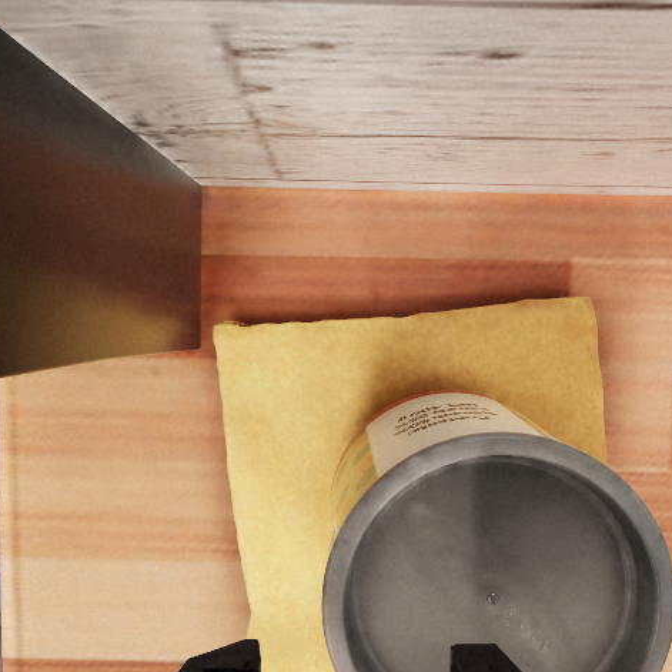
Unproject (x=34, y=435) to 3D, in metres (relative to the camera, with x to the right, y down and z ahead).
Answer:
(-0.086, 0.028, 0.182)

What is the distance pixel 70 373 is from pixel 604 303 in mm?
151

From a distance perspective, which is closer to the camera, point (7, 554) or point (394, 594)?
point (394, 594)

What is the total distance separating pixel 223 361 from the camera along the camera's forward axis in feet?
0.564

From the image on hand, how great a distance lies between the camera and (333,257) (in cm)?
17.9

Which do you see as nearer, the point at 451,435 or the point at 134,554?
the point at 451,435

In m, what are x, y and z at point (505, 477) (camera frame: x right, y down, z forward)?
(0.033, 0.027, 0.125)

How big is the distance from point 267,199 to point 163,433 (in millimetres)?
72

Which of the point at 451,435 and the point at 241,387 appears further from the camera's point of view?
the point at 241,387

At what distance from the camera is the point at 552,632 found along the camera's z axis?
0.419 feet

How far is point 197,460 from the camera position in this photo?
183 mm

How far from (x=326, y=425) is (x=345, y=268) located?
0.143 ft

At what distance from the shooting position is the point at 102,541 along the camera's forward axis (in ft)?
0.608

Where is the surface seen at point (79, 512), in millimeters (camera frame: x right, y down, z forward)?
(-74, 51, 185)

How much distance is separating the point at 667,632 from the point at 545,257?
9.6 cm

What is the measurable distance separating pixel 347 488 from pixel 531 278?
0.081 metres

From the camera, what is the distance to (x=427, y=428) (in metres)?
0.136

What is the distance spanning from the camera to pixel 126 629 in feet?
0.616

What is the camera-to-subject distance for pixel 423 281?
17.9 cm

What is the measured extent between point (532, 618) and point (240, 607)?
0.092 m

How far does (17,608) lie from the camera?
0.187 meters
